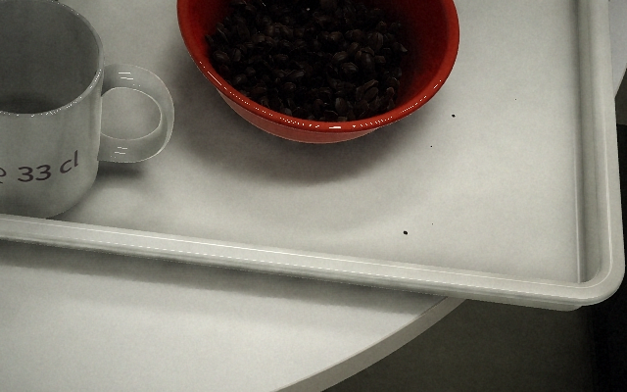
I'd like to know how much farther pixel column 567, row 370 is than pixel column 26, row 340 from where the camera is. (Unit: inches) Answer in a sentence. Pixel column 567, row 370 is more remote from the camera than pixel column 26, row 340 by 34.7 inches.
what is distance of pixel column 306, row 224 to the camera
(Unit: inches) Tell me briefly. The camera depth at pixel column 306, row 224 is 37.4 inches.
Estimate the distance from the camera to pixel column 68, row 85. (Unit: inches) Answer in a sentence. From where the picture was taken, pixel column 68, row 85 is about 37.1 inches away.
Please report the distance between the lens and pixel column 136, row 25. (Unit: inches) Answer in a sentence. Looking through the camera, pixel column 136, row 25 is about 40.0 inches away.
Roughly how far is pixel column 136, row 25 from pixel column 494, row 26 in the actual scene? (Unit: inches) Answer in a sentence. Going straight from pixel column 136, row 25 to pixel column 494, row 26 covers 8.8 inches.
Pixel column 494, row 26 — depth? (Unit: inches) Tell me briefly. The camera depth at pixel column 494, row 26 is 41.5 inches.
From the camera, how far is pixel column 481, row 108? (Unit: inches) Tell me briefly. Pixel column 481, row 108 sits 40.0 inches from the camera.
